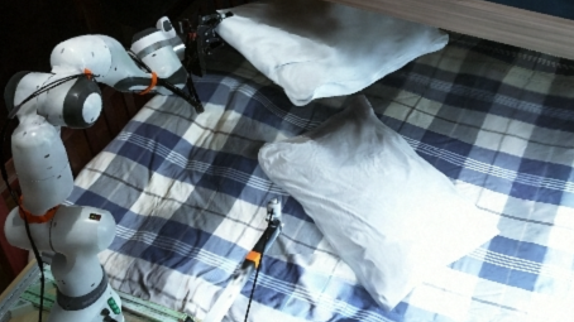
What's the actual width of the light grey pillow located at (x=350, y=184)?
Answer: 1.2 feet
